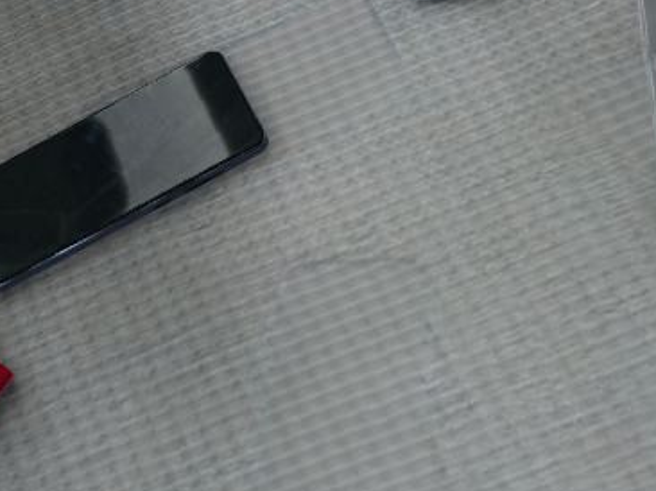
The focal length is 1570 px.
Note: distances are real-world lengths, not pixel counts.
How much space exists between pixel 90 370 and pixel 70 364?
0.012 metres

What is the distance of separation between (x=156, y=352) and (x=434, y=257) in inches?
5.57

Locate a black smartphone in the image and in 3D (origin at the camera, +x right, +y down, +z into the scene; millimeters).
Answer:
(17, 210), at (-163, -19, 818)

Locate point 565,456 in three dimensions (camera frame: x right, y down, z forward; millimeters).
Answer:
(102, 91, 681)

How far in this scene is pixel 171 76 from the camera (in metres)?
0.840

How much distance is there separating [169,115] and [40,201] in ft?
0.267

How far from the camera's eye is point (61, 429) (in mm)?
751

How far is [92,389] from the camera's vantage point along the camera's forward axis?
2.487ft

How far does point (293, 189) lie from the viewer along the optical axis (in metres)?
0.791

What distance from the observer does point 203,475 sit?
0.719 m

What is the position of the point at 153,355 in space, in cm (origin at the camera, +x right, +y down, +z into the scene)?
(-8.5, 5.3, 76.0)

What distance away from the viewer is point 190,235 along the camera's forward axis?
0.791 metres

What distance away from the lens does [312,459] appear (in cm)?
71.0

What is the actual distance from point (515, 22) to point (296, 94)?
0.116 m

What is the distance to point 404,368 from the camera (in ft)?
2.373
